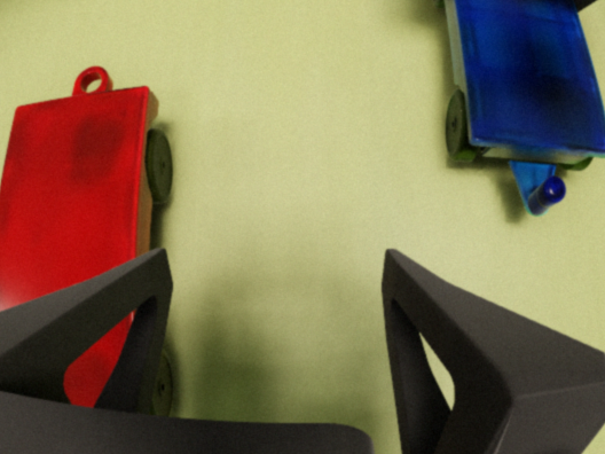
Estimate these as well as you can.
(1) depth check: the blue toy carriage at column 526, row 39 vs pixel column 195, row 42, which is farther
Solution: Pixel column 195, row 42 is deeper.
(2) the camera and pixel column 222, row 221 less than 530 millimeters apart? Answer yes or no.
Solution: Yes
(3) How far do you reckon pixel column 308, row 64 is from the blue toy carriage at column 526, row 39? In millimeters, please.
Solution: About 117 millimeters apart.
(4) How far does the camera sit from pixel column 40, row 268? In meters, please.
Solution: The depth is 0.166 meters.
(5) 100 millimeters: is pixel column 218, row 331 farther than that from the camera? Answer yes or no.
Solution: Yes
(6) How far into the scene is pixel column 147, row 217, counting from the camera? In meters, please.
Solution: Approximately 0.184 meters.
